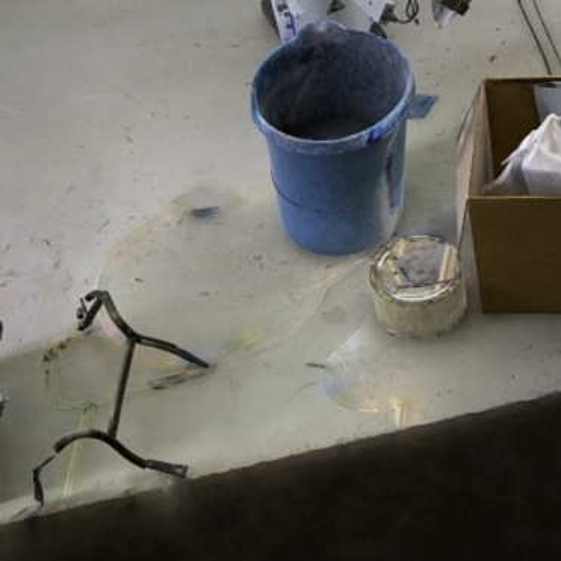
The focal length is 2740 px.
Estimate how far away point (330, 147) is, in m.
4.447
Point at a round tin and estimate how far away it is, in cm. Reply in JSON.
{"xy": [454, 304], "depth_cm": 451.7}
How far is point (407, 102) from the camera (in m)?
4.494
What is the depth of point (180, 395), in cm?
451.5
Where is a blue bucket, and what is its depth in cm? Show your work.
Pixel: (356, 158)
Edges: (314, 253), (341, 24)
Size in the image = √((341 - 314)² + (253 - 24)²) = 231 px
Real size ≈ 39.1 cm
Distance = focal length · real size / size in the image = 2740 · 39.1 / 231 = 463.8 cm
